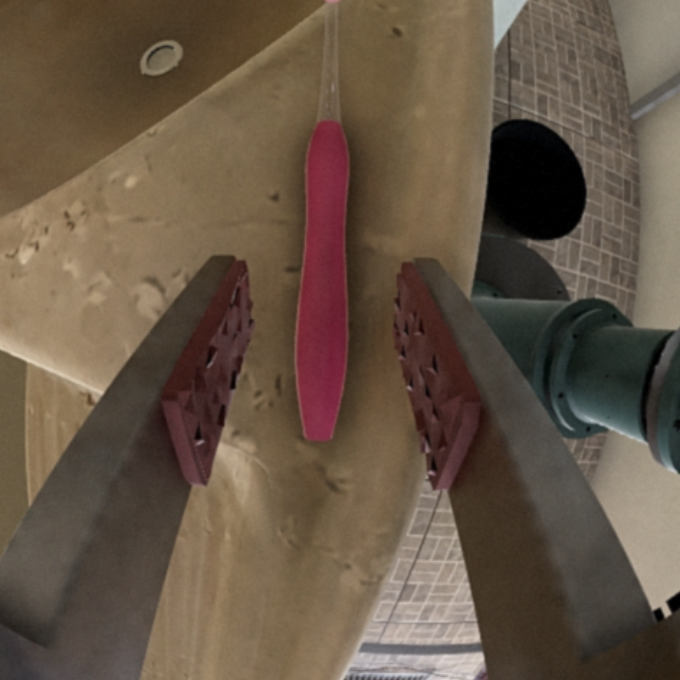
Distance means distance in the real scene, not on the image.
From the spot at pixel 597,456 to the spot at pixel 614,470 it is 99 millimeters.
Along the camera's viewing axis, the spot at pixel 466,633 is 1157 millimeters out.
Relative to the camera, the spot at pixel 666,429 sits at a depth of 191 millimeters.
